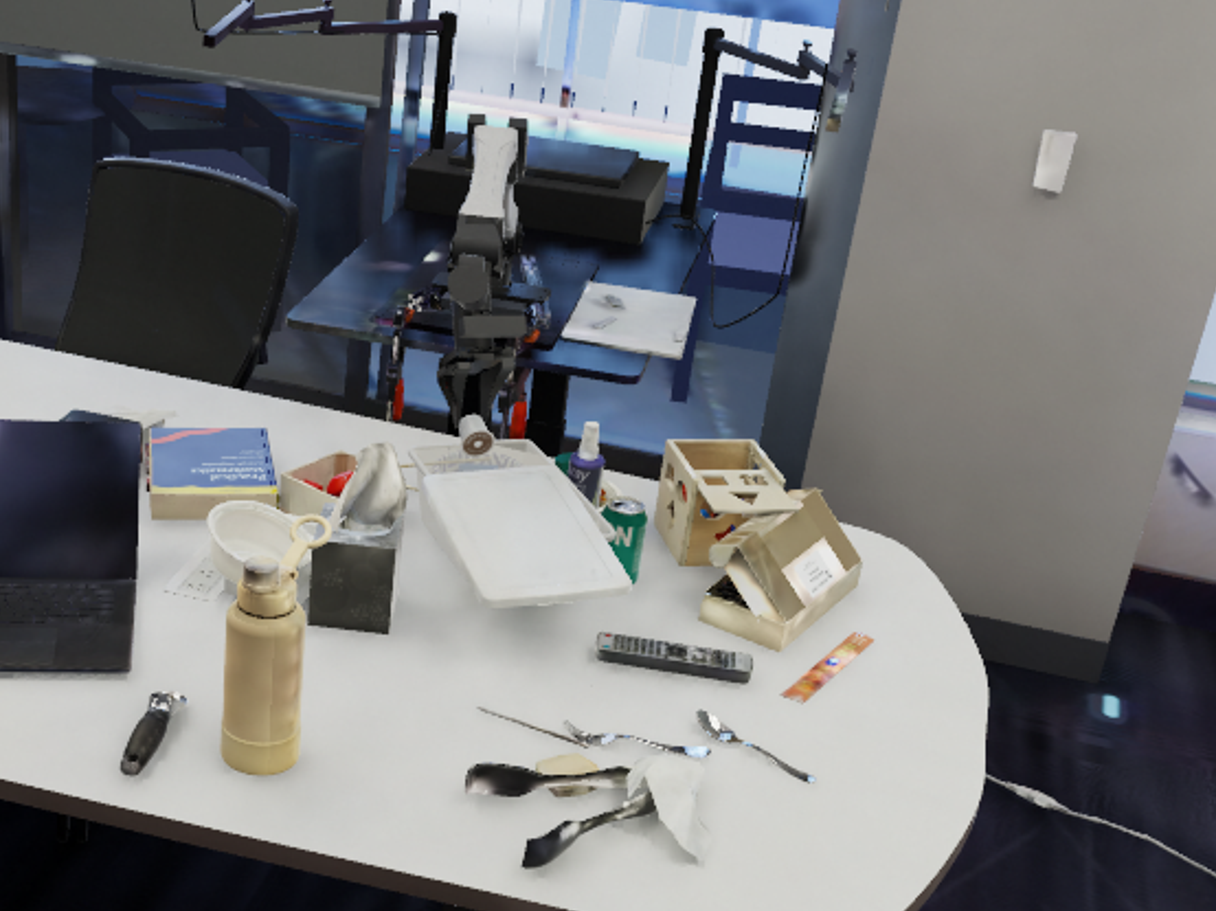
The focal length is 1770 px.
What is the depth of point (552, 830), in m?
1.911
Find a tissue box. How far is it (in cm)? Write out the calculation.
Pixel: (365, 580)
Opposite edges: (349, 629), (367, 446)
Span in the image = √((367 − 349)² + (629 − 446)²) = 184 px
Actual span ≈ 24.8 cm
Depth = focal length × actual span / span in the image = 1770 × 24.8 / 184 = 238.6 cm
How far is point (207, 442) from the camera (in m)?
2.738
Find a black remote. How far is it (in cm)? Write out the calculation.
Pixel: (642, 650)
Opposite edges: (594, 645), (752, 670)
Span in the image = √((752 − 594)² + (670 − 645)²) = 160 px
Actual span ≈ 20.4 cm
Depth = focal length × actual span / span in the image = 1770 × 20.4 / 160 = 225.7 cm
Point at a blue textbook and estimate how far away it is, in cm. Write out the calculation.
Pixel: (200, 473)
Opposite edges: (147, 474), (273, 474)
Span in the image = 273 − 147 = 126 px
Actual span ≈ 18.7 cm
Depth = focal length × actual span / span in the image = 1770 × 18.7 / 126 = 262.7 cm
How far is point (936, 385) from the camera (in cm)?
370.2
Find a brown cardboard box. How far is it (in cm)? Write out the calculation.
Pixel: (811, 543)
Opposite edges: (740, 527), (809, 625)
Span in the image = √((809 − 740)² + (625 − 527)²) = 120 px
Actual span ≈ 16.4 cm
Depth = focal length × actual span / span in the image = 1770 × 16.4 / 120 = 241.9 cm
